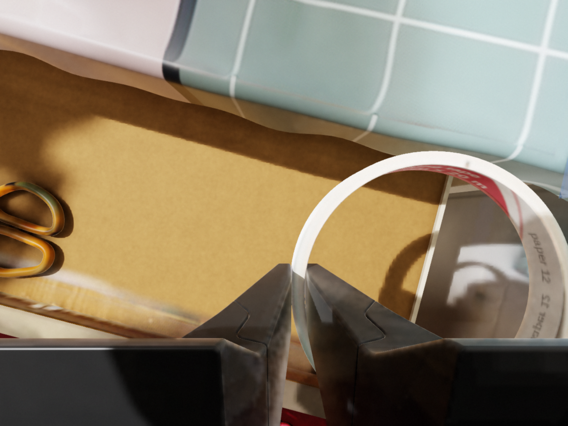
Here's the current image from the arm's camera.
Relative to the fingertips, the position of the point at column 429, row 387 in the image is lower.
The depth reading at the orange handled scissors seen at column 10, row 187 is 20cm.
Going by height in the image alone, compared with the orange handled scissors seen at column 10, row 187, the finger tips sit lower.
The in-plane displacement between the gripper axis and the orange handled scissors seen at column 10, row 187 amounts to 19cm left and 1cm up.
